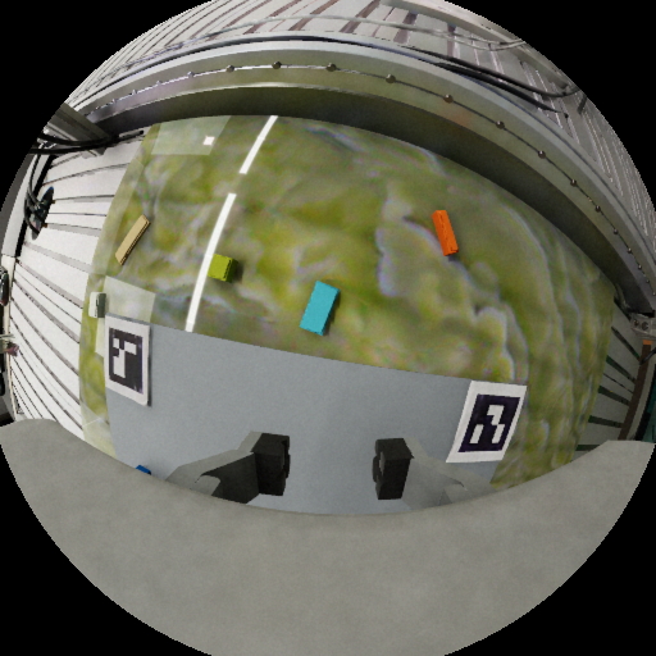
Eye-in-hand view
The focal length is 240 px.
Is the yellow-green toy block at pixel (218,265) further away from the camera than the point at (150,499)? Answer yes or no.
yes
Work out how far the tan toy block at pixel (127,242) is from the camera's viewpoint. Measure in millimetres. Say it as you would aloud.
one hundred fifty millimetres
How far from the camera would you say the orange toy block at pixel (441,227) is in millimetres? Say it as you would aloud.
one hundred forty-two millimetres
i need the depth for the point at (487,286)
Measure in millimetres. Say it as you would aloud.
one hundred fifty-two millimetres
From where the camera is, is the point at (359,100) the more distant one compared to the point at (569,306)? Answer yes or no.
no
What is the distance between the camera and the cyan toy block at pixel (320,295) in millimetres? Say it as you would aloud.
one hundred forty-nine millimetres
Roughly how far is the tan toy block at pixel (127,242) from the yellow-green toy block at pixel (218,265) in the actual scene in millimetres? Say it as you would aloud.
one hundred eleven millimetres
